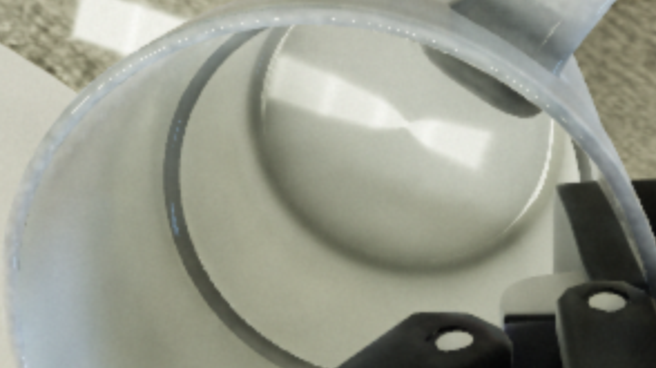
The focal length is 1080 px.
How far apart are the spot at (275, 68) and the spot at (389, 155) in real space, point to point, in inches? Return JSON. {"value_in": 1.2}
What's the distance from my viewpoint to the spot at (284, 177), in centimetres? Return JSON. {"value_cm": 23.9}
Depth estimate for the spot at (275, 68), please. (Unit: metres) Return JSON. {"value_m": 0.230}
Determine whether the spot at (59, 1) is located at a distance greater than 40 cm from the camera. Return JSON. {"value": false}
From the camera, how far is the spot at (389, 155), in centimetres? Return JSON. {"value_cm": 23.2}
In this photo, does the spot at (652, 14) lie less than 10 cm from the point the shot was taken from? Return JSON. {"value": false}
